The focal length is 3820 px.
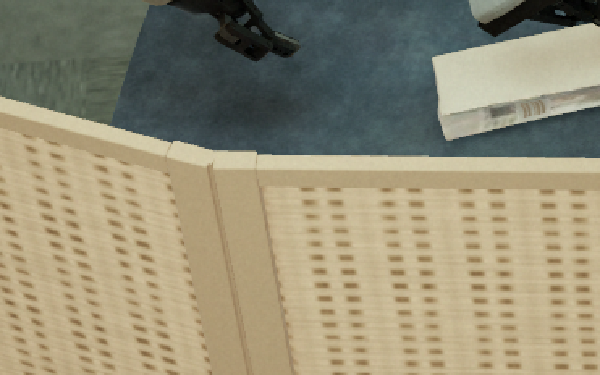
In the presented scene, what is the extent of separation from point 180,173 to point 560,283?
0.319 meters

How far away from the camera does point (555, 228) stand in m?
2.945

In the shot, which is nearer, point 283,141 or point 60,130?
point 60,130

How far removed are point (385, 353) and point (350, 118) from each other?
1000 millimetres

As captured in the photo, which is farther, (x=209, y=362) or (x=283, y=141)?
(x=283, y=141)

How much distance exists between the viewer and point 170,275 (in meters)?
3.083

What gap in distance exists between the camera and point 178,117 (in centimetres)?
412.0

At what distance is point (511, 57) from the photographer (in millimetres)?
4062

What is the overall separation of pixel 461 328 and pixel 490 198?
0.187 metres

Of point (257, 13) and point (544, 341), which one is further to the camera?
point (257, 13)

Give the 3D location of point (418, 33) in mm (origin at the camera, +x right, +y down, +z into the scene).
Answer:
(128, -168, 4148)

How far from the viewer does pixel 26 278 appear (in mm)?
3184

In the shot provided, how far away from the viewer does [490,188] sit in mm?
2892

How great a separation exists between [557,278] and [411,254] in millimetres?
117

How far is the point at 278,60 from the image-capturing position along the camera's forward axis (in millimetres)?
4149

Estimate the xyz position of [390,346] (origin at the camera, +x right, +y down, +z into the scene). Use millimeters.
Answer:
(74, 130, 3105)

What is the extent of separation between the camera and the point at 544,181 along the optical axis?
2.879 metres
